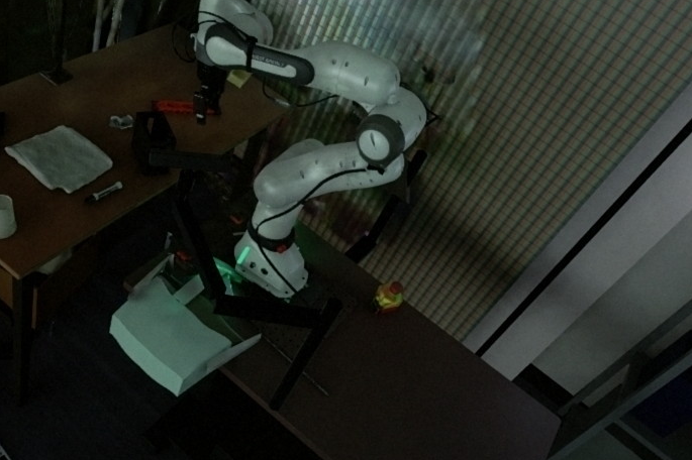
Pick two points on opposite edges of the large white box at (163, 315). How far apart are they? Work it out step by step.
True size ≈ 29.3 cm
Opposite edges: (133, 287), (218, 367)
Size in the image = √((218 - 133)² + (367 - 287)²) = 117 px
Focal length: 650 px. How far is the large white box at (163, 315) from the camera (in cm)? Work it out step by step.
Distance from the camera = focal length × true size / size in the image = 650 × 29.3 / 117 = 162.8 cm
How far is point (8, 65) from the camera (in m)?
2.769
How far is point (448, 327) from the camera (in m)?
2.742
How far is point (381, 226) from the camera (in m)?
2.096
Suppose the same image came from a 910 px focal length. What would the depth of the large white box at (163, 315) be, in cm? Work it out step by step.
Distance from the camera = focal length × true size / size in the image = 910 × 29.3 / 117 = 227.9 cm
